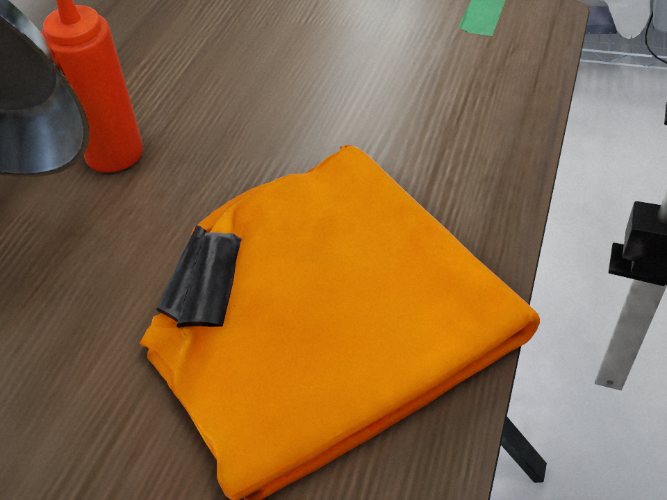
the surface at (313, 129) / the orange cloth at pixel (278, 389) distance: 19.3 cm
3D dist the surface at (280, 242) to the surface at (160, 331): 7.0 cm
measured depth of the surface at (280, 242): 37.4 cm
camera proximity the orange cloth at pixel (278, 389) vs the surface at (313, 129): the orange cloth at pixel (278, 389)
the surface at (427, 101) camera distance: 47.8 cm
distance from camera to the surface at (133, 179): 44.4 cm
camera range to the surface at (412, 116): 46.9 cm
